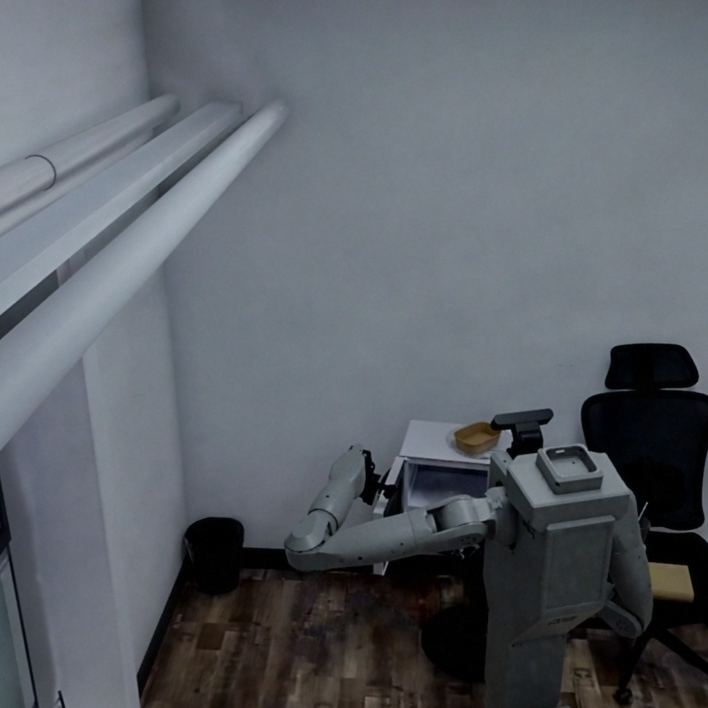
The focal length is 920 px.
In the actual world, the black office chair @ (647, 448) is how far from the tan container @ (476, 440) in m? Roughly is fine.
It's about 0.8 m.
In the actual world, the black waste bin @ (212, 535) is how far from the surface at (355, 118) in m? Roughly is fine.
It's about 1.9 m.
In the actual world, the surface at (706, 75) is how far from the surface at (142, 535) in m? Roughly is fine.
It's about 2.6 m.
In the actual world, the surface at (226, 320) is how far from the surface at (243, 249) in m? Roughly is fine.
It's about 0.3 m.
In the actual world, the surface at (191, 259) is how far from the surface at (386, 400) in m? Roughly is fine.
It's about 1.0 m.
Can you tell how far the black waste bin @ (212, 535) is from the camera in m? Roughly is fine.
The camera is 4.1 m from the black waste bin @ (212, 535).
